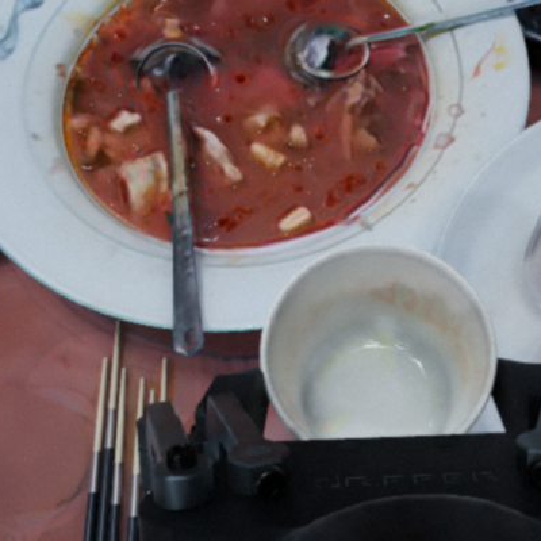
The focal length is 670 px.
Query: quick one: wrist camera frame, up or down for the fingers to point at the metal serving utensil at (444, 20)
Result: up
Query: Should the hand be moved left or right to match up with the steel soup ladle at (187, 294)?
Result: left
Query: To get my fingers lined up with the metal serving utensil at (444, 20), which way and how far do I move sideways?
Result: right: 5.9 centimetres
